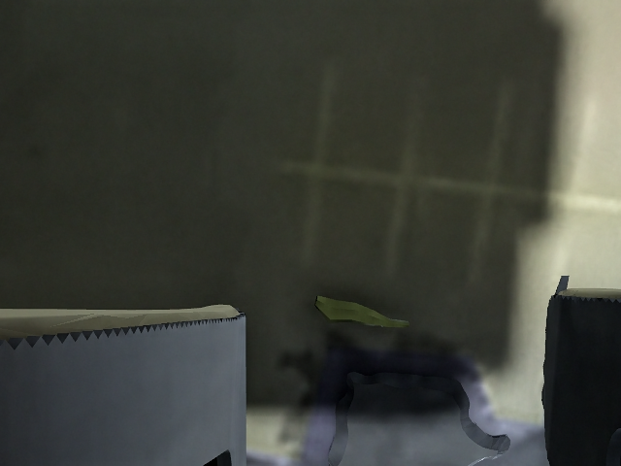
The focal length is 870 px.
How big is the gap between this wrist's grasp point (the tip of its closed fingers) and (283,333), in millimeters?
24

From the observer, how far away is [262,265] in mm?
104

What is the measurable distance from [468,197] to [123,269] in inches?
1.65

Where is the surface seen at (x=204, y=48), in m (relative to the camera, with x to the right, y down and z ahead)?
(-0.012, -0.021, 0.097)

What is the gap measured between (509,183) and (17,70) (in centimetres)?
5.8

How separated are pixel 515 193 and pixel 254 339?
3.6 centimetres

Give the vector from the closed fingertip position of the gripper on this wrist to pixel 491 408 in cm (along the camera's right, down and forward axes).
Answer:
(1.5, 1.0, 2.3)

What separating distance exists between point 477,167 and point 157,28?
0.040 meters

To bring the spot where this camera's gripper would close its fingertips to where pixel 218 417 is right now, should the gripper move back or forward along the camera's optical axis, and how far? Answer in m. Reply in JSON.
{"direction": "back", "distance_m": 0.027}

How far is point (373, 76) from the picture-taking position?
0.098m

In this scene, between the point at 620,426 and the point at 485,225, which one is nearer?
the point at 620,426

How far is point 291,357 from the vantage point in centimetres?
10.8

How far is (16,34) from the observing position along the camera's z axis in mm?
97

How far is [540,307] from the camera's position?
0.347 feet

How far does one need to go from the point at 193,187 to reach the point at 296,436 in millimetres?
35

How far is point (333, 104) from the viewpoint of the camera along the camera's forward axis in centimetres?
9.9

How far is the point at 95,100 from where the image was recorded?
0.324 feet

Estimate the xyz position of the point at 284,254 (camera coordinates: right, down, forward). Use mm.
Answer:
(-3, 3, 104)

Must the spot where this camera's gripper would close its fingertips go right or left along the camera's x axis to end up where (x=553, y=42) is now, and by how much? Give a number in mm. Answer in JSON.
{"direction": "right", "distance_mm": 19}

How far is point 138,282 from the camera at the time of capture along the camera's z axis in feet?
0.344

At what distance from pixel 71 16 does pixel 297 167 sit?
1.19 inches

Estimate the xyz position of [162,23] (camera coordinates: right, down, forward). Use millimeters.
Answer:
(-16, -23, 96)

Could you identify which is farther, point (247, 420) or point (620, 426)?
point (247, 420)

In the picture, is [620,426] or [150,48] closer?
[620,426]

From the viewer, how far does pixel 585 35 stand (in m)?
0.096
